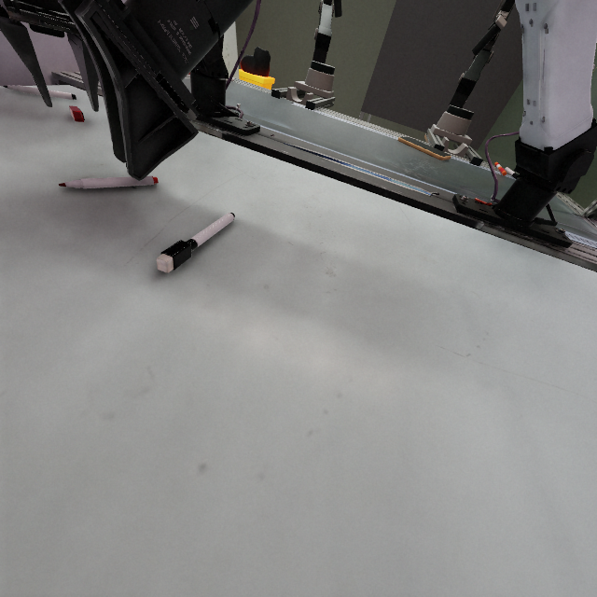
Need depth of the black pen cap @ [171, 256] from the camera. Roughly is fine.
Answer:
8 inches.
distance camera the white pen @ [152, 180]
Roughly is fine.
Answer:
12 inches.
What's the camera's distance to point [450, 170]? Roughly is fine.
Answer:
27 inches.
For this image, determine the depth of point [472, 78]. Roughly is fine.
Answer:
34 inches.
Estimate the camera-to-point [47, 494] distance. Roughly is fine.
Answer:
4 inches.
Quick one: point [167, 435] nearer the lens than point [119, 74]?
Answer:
Yes.
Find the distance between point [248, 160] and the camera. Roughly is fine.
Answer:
17 inches.
